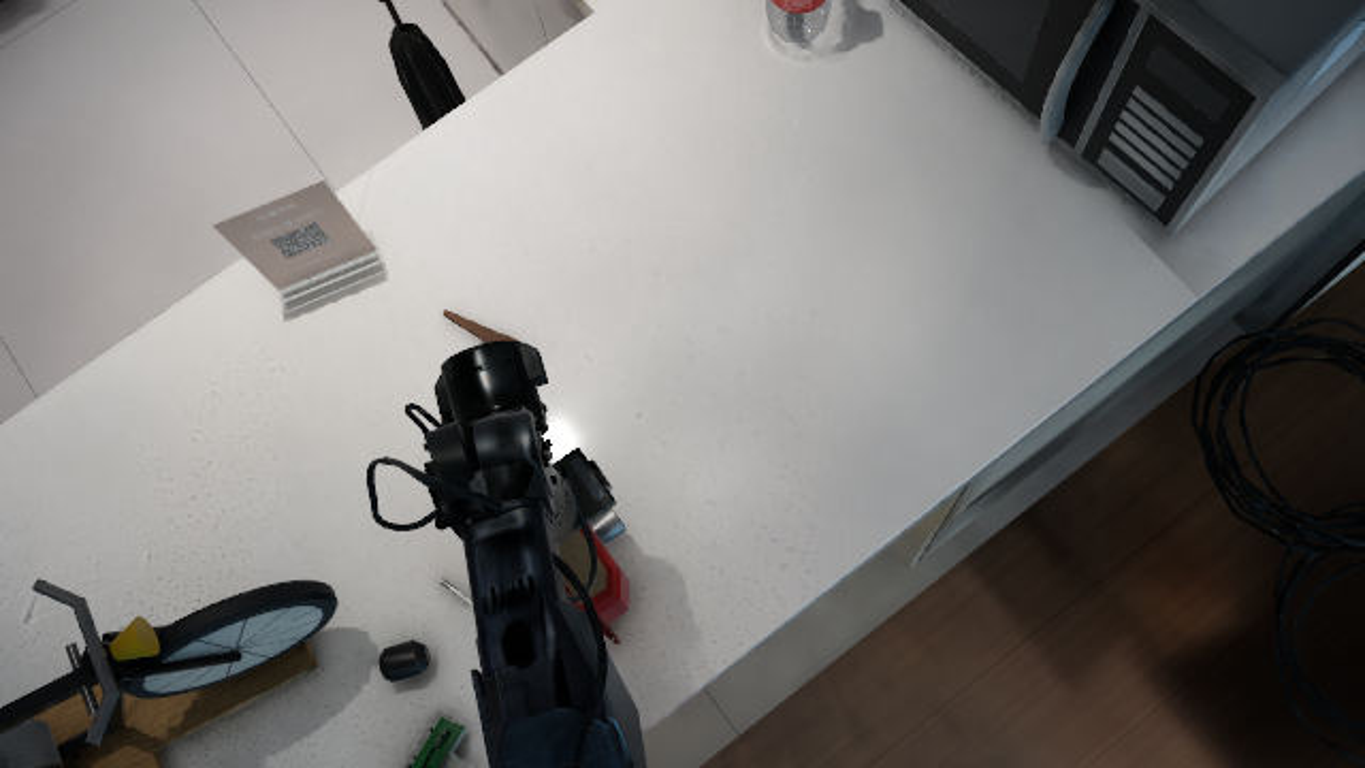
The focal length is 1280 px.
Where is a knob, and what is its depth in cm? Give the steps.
Position in the image: (419, 658)
Opposite edges: (380, 668), (430, 653)
Size in the image = √((430 − 380)² + (668 − 653)²) = 52 px
Real size ≈ 4.4 cm
Distance = focal length × real size / size in the image = 1280 × 4.4 / 52 = 108.3 cm
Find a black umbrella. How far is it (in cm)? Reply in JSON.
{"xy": [436, 84], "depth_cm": 180.6}
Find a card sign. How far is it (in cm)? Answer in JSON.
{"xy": [323, 259], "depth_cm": 121.7}
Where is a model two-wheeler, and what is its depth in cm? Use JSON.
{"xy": [146, 683], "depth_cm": 100.9}
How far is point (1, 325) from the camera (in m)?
2.20
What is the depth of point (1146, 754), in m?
1.87
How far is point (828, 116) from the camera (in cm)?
125.9
